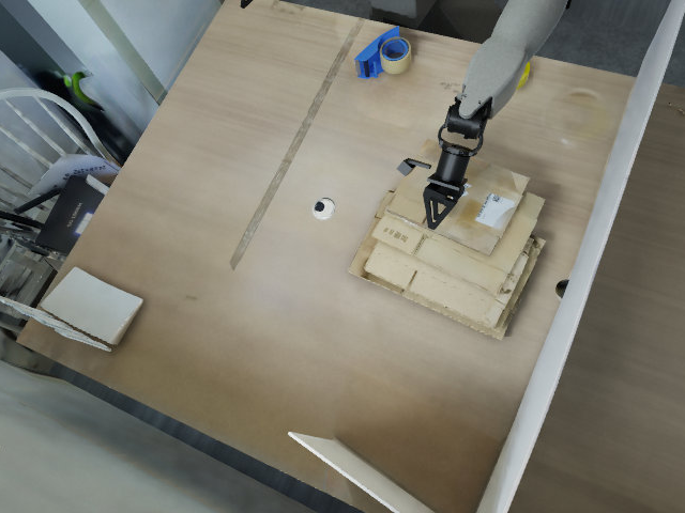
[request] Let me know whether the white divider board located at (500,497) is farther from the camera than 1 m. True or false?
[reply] False
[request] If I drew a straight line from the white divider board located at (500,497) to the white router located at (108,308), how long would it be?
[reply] 0.99 m
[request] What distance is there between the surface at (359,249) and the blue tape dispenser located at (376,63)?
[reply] 0.57 m
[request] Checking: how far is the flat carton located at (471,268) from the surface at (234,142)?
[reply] 0.74 m
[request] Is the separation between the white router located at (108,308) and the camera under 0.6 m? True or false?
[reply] False
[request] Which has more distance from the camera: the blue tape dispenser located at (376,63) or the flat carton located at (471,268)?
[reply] The blue tape dispenser
